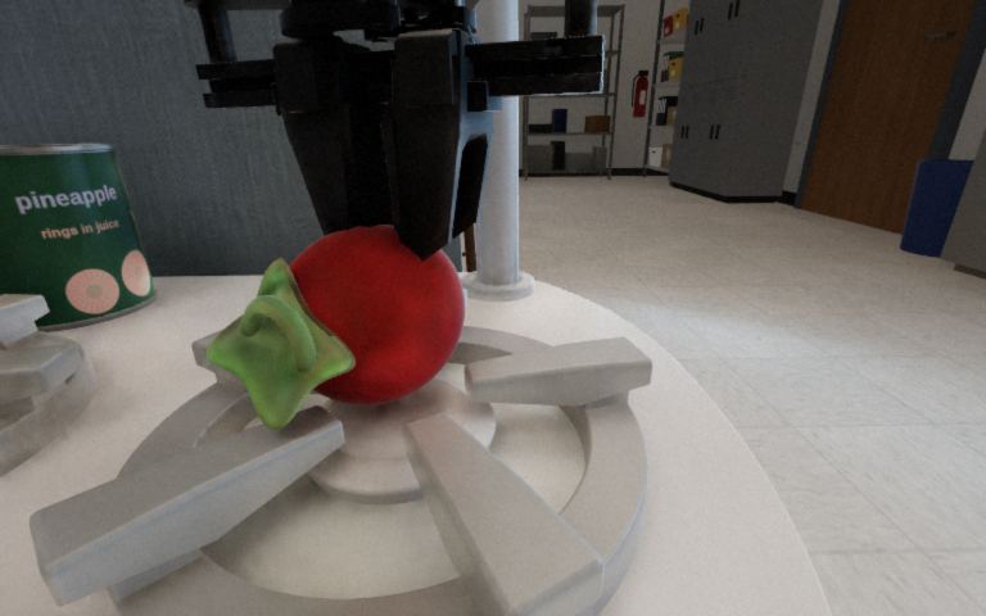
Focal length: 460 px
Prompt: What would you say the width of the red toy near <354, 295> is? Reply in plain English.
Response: It measures about 56 millimeters.

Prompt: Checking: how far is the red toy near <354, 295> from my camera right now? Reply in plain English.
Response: The depth is 101 millimeters.

